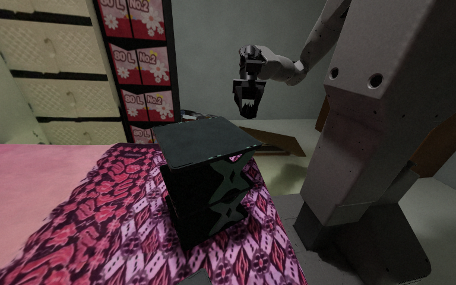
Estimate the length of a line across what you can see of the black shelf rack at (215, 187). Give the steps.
Physical size ≈ 34.3 cm
Opposite edges: (203, 118), (224, 230)
Apparent size = sqrt((224 - 203)^2 + (230 - 118)^2) = 114 px
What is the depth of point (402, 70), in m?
0.311
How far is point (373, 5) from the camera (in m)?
0.346
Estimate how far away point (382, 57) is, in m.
0.334
